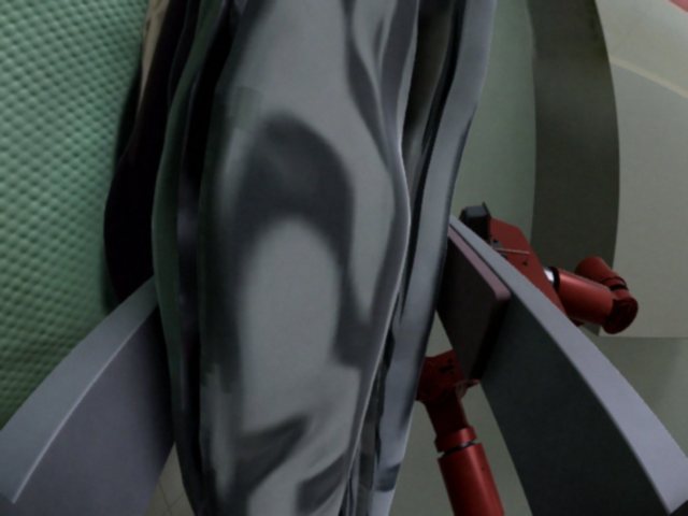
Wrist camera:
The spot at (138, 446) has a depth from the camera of 2.8cm.
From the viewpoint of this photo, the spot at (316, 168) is 3.0cm away.
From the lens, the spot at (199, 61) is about 2.5cm away.
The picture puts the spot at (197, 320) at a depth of 3.2cm.
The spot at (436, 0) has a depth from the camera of 5.1cm.
